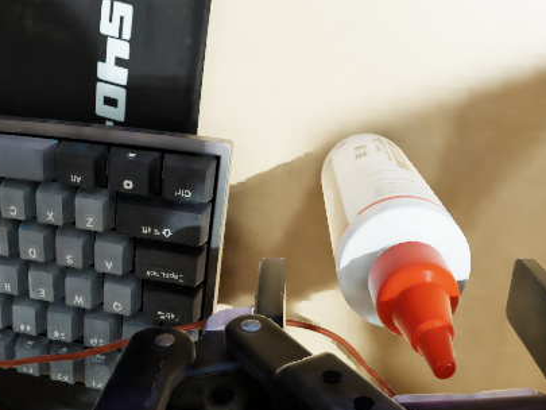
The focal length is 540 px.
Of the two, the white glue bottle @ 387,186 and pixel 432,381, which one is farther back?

pixel 432,381

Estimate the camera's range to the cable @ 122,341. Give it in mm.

219 mm

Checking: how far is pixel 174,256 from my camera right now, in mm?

225 mm

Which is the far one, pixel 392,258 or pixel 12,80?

pixel 12,80

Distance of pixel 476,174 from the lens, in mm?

247 mm

